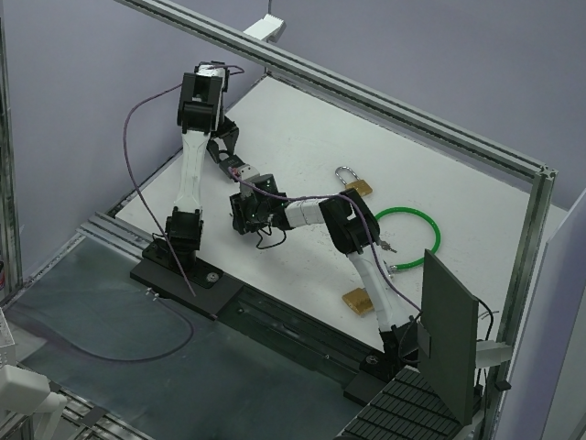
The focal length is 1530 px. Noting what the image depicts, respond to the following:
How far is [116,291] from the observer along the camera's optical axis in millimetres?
3648

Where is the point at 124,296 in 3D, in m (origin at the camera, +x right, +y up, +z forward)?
(-0.399, -0.182, 3.637)

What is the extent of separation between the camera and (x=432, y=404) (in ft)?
9.704

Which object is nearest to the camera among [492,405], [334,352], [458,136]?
[458,136]

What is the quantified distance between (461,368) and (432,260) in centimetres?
21.2

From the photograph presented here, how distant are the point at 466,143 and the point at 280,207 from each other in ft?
3.380

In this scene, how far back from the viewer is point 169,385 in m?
3.446

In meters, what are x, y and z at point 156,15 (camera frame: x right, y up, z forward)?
(-0.253, 0.378, 2.824)

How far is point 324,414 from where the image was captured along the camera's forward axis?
11.206ft

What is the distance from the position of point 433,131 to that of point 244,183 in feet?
3.440

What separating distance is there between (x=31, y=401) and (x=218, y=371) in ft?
2.015

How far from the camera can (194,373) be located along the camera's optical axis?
347.7 cm

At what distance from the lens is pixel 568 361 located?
2.973m

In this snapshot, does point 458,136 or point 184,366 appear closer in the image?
point 458,136

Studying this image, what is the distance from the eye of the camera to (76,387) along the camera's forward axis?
3423 mm

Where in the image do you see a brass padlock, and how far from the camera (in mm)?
[365,188], 3954 mm

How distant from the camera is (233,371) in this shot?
3.489 m

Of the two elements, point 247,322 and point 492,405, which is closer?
point 492,405
